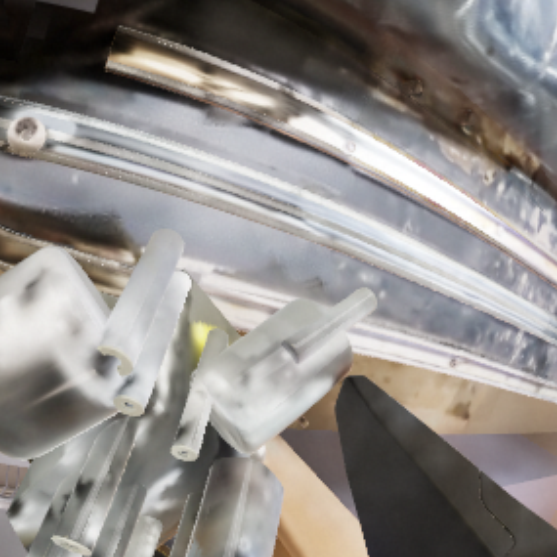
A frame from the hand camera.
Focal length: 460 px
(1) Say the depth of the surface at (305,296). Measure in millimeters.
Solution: approx. 222 mm
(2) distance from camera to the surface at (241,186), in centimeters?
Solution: approx. 18.6 cm
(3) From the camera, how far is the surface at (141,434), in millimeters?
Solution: approx. 69 mm
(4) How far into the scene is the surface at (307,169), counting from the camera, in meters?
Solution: approx. 0.210 m
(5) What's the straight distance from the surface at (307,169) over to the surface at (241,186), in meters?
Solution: approx. 0.040 m
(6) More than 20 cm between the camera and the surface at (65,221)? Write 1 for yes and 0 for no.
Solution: 0
